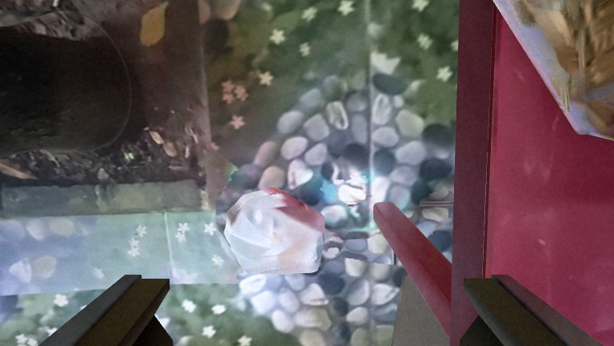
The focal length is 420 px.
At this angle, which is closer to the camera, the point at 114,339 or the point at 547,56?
the point at 114,339

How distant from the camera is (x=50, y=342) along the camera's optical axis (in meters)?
0.08

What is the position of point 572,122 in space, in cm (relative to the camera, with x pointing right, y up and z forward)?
(12.4, 2.3, 19.8)

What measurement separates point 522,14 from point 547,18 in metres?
0.01

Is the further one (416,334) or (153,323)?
(416,334)

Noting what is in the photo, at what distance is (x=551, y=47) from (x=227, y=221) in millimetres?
558

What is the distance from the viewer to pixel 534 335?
82 mm

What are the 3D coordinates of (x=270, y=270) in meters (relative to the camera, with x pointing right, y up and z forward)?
(-0.058, -0.155, 0.674)

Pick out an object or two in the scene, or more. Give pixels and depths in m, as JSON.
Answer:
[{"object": "white plastic bag", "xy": [260, 243], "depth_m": 0.631}]

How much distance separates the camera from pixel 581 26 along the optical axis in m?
0.19

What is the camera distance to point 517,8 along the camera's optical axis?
0.19 metres

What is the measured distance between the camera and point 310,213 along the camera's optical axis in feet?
2.09

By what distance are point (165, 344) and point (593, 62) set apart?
0.20 metres

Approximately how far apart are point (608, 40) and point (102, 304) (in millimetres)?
205

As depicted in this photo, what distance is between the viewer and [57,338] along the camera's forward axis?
0.262 feet

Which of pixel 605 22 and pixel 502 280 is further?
pixel 605 22

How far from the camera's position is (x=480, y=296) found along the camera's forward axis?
0.10m

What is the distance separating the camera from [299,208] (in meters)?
0.63
